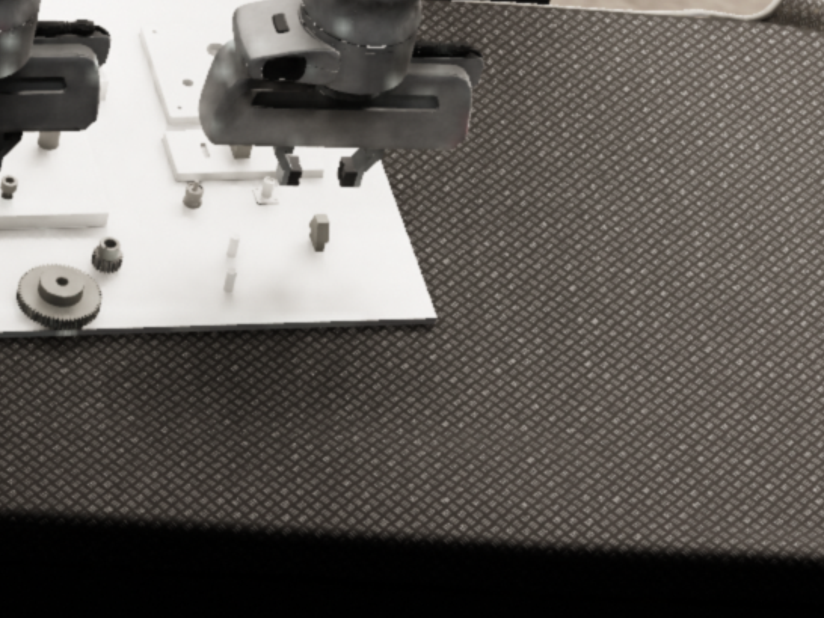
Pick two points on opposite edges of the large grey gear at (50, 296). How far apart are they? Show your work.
Physical span ≈ 6.5 cm
Endpoints: (16, 296), (102, 296)
Apparent span = 102 − 16 = 86 px
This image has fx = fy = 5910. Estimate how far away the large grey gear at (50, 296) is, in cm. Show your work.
Depth = focal length × physical span / apparent span = 5910 × 6.5 / 86 = 446.7 cm
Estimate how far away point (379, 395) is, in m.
4.35
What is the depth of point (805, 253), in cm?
453.0
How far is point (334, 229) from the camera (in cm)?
447.1
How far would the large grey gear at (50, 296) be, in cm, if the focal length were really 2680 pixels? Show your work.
Depth = focal length × physical span / apparent span = 2680 × 6.5 / 86 = 202.6 cm
